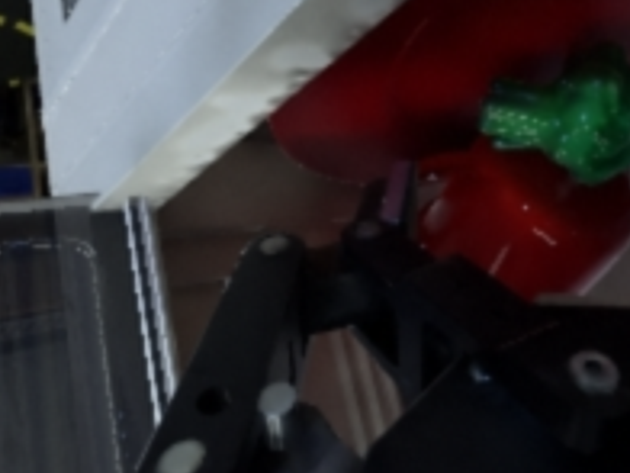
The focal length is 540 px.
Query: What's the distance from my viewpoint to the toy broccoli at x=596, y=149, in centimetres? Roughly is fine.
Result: 17 cm.
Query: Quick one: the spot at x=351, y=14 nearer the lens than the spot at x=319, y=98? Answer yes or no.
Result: yes
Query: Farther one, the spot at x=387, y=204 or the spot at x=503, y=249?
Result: The more distant is the spot at x=503, y=249.
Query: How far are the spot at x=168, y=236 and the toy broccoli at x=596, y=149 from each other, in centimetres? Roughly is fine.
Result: My estimate is 16 cm.
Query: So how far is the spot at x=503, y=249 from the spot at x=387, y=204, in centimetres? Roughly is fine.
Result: Looks like 9 cm.
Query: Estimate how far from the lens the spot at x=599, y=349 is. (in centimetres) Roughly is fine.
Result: Close to 7 cm.
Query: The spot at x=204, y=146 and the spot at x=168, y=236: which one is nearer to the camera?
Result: That would be the spot at x=204, y=146.
